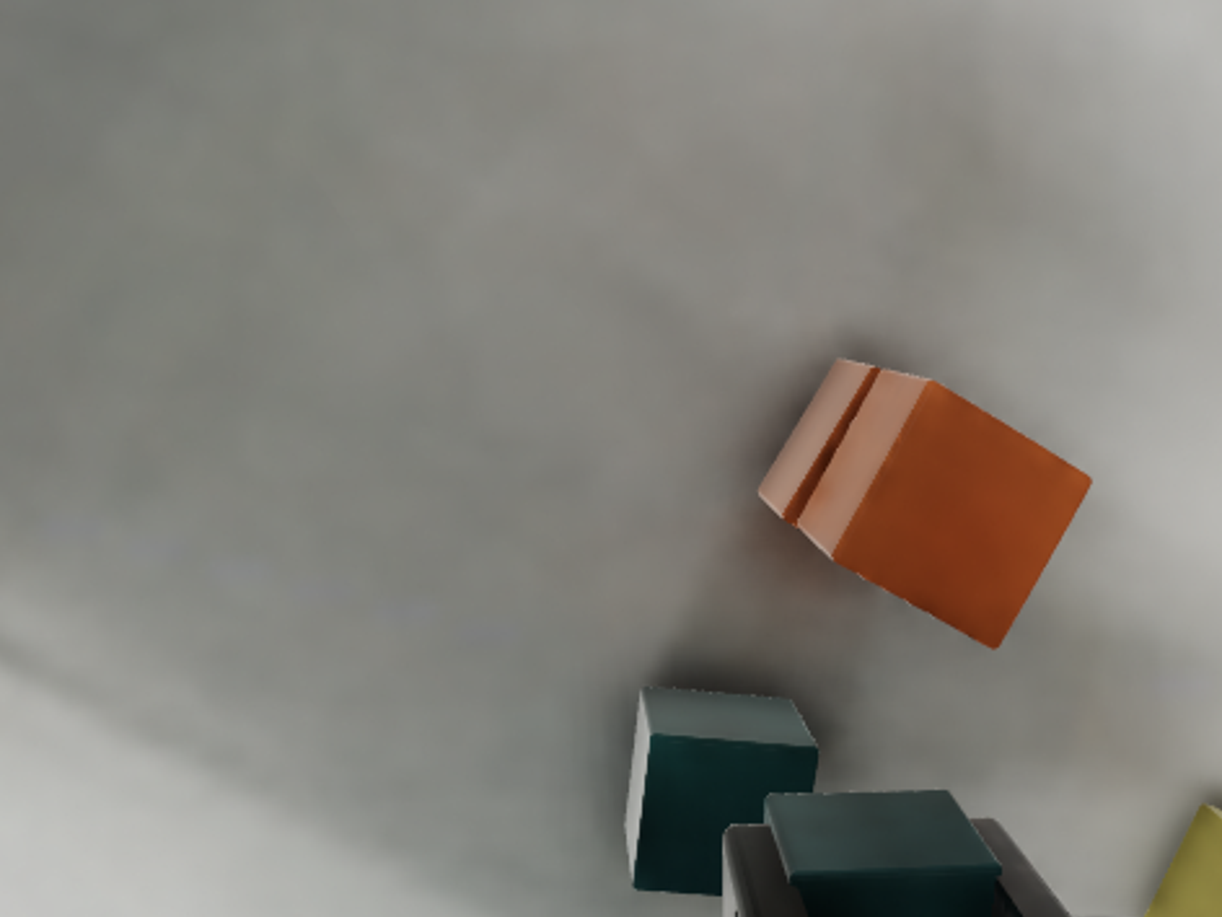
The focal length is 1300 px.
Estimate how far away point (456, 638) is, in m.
0.21
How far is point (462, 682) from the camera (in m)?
0.21
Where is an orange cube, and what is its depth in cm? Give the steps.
Location: (910, 467)
Edges: (893, 594), (993, 414)
Size in pixels = sqrt((993 - 893)^2 + (594 - 414)^2) = 206 px
True size ≈ 2.6 cm
Distance = focal length * true size / size in pixels = 1300 * 2.6 / 206 = 16.4 cm
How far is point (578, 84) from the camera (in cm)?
19.1
